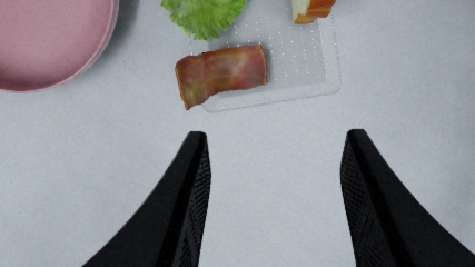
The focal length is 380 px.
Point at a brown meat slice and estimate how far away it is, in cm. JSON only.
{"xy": [218, 66], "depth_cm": 38.7}
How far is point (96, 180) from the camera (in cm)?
42.9
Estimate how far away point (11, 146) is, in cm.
42.7
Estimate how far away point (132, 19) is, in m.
0.40
